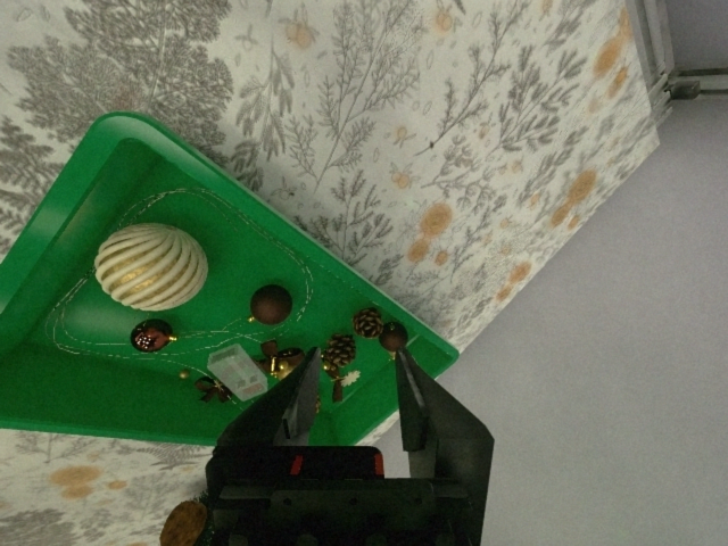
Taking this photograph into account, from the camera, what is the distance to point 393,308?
25.2 centimetres

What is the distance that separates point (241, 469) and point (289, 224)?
0.13m

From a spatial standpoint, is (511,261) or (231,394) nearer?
(231,394)

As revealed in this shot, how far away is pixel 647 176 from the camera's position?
35.2 cm

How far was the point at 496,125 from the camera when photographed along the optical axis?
9.97 inches

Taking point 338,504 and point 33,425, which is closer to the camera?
point 338,504

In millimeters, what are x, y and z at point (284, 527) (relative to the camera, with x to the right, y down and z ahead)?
(-25, 79, 80)

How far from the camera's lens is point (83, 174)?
0.412 feet

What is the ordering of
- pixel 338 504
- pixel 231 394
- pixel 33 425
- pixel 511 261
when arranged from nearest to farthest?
pixel 338 504, pixel 33 425, pixel 231 394, pixel 511 261

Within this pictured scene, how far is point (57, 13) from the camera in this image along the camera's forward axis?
0.444ft

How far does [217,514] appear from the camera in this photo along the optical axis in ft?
0.26

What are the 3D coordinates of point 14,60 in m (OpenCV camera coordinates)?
(-0.189, -0.115, 0.139)

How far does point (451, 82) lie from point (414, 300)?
0.24m

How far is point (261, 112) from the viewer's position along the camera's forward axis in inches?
7.32

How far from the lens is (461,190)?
0.28 meters

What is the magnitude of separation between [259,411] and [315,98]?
207mm

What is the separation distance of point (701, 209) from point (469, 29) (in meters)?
0.35

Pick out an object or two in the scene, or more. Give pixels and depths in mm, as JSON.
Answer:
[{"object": "clear plastic case", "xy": [223, 360], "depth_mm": 268}, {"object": "brown ball ornament", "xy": [266, 308], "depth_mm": 231}, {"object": "pine cone", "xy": [370, 317], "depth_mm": 297}, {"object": "brown decoration", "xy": [336, 357], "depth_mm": 303}, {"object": "shiny dark red ball ornament", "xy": [151, 330], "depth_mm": 221}]
